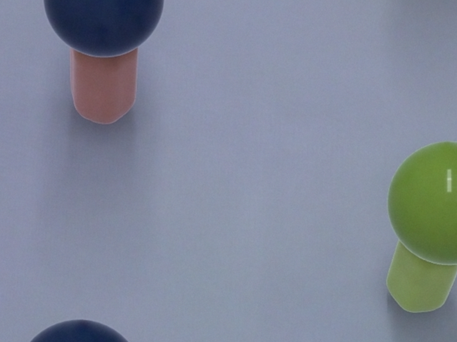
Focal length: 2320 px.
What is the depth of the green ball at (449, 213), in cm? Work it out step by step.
True span ~ 3.4 cm
Opposite edges: (449, 141), (449, 264)
Span in the image = 264 - 141 = 123 px
Distance = focal length * true span / span in the image = 2320 * 3.4 / 123 = 64.1 cm
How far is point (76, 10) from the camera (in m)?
0.653
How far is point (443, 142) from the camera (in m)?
0.648
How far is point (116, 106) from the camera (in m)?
0.712
